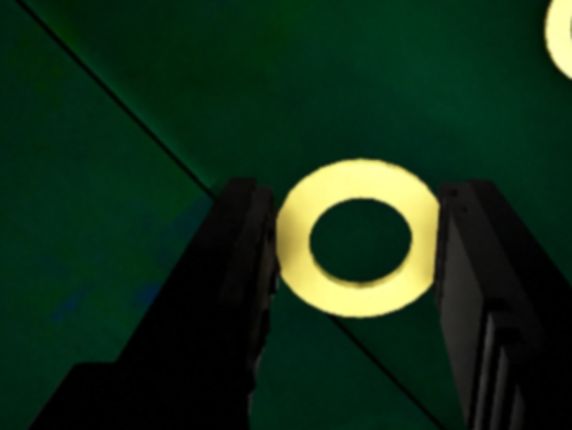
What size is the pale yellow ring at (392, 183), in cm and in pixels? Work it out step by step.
Real size ≈ 2.1 cm
Edge pixels: (276, 231), (435, 244)
Size in pixels = sqrt((435 - 276)^2 + (244 - 231)^2) = 160 px
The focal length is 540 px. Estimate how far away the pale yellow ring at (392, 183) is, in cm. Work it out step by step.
Depth = focal length * real size / size in pixels = 540 * 2.1 / 160 = 7.1 cm
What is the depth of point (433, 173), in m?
0.112
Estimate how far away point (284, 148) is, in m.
0.110
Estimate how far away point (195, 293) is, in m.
0.048
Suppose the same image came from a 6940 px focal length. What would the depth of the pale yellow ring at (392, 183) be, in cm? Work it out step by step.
Depth = focal length * real size / size in pixels = 6940 * 2.1 / 160 = 91.1 cm
